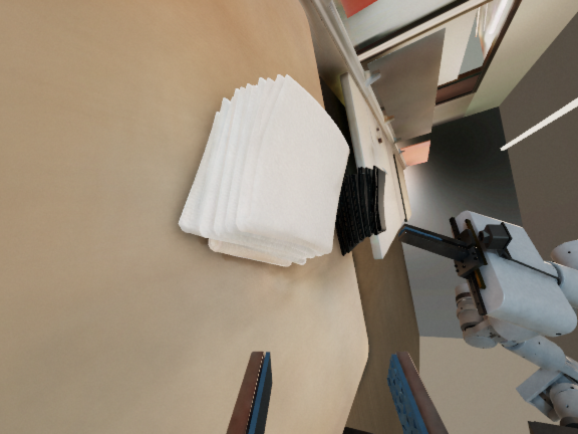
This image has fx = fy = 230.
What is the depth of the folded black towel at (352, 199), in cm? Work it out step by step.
Real size ≈ 15.1 cm
Opposite edges: (350, 174), (357, 243)
Size in pixels = √((357 − 350)² + (243 − 174)²) = 69 px
Distance = focal length × real size ÷ size in pixels = 230 × 15.1 ÷ 69 = 50.3 cm
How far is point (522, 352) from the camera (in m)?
0.55
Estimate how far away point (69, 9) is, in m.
0.15
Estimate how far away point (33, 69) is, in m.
0.13
